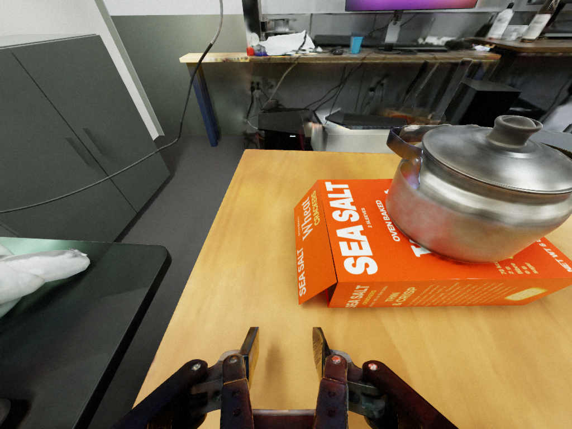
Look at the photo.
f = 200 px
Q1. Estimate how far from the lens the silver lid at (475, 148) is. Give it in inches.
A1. About 5.5 in

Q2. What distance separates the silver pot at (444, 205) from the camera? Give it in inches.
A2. About 5.6 in

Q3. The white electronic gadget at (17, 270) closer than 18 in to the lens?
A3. Yep

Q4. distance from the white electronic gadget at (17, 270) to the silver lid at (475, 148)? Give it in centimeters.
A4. About 40.5 cm

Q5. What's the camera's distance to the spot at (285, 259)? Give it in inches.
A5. About 9.5 in

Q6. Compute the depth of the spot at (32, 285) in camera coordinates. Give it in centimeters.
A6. About 20.1 cm

